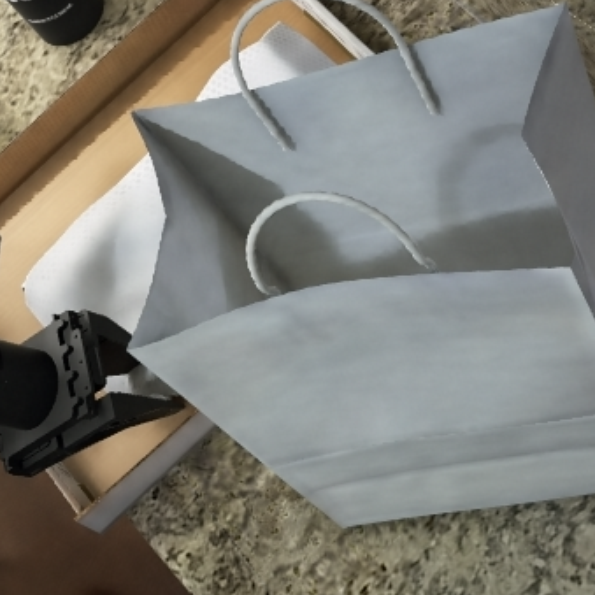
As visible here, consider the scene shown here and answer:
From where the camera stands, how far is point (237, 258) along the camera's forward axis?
33.76 inches

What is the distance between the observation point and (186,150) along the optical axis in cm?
78.8

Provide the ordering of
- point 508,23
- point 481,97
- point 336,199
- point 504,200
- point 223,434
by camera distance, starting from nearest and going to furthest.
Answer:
point 336,199, point 508,23, point 481,97, point 504,200, point 223,434

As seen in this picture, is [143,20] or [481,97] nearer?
[481,97]

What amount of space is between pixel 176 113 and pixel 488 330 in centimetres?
20.4

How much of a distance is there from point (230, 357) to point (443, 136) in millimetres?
178

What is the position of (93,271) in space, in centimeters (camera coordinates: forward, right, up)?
(106.8, -15.6, 2.0)

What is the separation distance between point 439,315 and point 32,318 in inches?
21.62

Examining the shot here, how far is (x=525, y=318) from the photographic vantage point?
2.235 ft

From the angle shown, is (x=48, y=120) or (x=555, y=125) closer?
(x=555, y=125)

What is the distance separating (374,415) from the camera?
79.9cm

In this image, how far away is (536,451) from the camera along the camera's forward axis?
864 mm

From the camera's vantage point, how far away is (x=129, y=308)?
1.060 m

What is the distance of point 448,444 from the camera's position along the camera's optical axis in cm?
84.2

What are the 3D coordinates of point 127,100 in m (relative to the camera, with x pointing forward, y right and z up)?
(1.214, -0.148, 0.170)

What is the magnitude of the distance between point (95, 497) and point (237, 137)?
0.395m

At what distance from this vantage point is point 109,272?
1.071m
